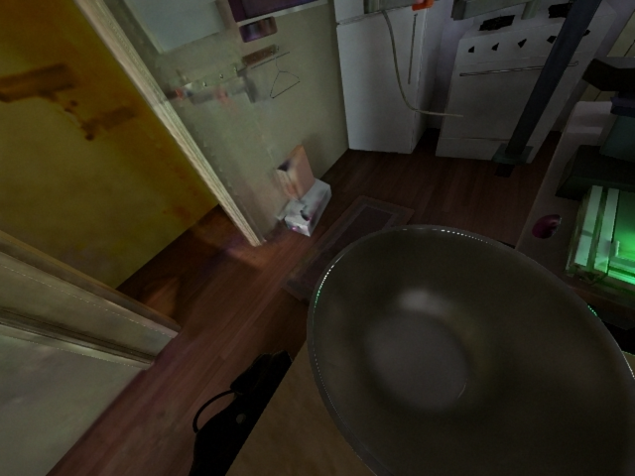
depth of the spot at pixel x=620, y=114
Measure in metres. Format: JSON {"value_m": 0.428}
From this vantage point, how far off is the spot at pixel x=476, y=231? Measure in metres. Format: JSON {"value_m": 1.471}
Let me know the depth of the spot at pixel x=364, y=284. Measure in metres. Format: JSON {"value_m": 0.332}
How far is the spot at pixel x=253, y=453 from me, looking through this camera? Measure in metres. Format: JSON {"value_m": 0.266}
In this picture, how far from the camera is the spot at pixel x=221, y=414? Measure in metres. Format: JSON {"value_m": 0.879}
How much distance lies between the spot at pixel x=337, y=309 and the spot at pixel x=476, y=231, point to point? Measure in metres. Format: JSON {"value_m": 1.615}
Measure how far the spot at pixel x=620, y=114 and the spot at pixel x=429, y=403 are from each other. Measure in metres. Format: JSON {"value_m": 0.691}
